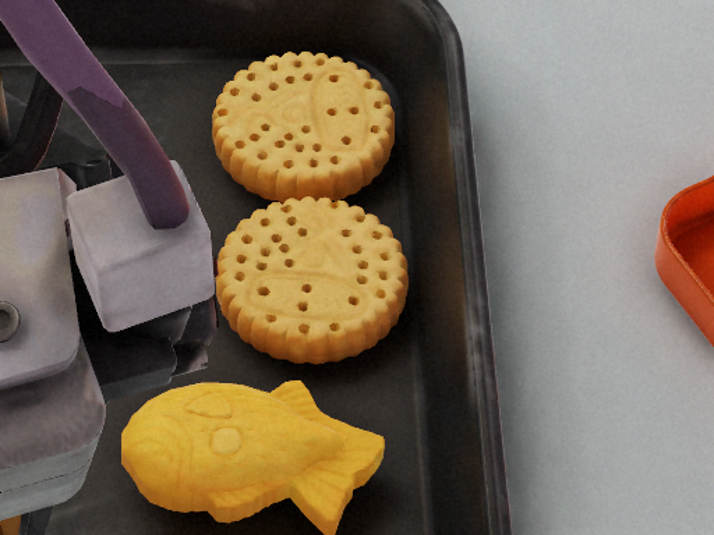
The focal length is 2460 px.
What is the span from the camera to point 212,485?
1.876 ft

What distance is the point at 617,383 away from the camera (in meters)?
0.616

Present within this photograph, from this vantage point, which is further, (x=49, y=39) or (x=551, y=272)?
(x=551, y=272)

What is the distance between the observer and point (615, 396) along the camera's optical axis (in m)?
0.613

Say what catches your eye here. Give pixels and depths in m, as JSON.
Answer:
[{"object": "orange fish shaped cookie", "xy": [251, 461], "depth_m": 0.574}, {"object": "round cookie", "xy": [317, 290], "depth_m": 0.615}]

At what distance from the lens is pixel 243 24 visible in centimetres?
68.0

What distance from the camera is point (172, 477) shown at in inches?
22.48

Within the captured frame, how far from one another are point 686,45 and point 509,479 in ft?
0.523

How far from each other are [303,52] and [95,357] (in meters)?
0.313

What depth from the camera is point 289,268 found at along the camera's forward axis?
2.034 feet

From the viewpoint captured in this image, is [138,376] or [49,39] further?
[138,376]

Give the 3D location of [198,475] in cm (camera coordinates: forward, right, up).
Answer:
(57.1, -3.7, -4.8)

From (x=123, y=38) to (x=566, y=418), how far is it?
0.170 meters

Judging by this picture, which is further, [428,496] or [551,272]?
[551,272]

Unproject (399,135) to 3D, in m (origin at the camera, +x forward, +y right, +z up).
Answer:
(0.665, 0.012, 0.036)

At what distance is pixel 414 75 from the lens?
2.187 feet

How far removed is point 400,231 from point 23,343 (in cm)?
29.4

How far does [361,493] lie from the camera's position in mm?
591
